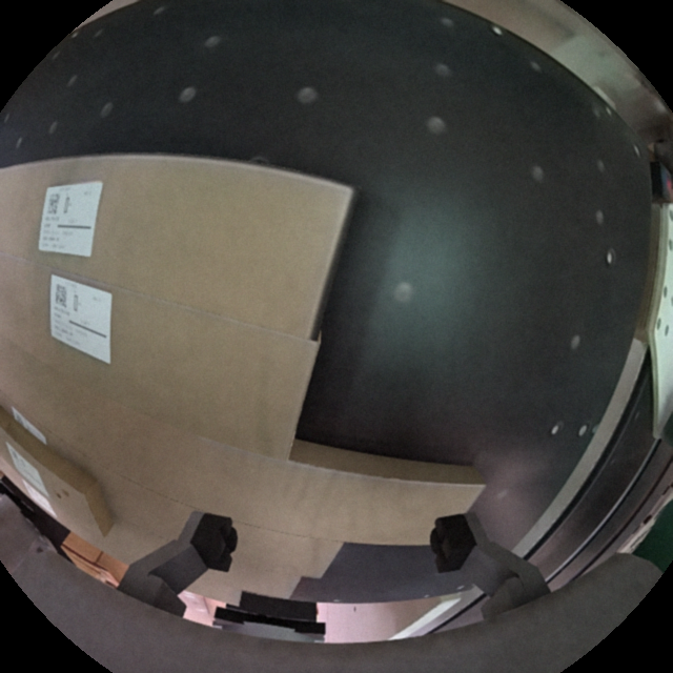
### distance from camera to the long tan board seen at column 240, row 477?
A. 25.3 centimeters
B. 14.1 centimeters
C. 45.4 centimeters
B.

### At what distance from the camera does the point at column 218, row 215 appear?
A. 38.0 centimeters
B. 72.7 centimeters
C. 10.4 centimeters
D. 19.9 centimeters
C.

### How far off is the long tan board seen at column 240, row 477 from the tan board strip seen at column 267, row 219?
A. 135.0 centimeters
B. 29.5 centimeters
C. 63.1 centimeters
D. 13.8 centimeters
D.

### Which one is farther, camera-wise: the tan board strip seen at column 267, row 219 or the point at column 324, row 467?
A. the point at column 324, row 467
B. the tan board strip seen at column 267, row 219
A.

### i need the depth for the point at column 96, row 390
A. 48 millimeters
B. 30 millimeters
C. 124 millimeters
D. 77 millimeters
C.

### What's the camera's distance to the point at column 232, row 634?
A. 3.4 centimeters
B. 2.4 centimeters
A.

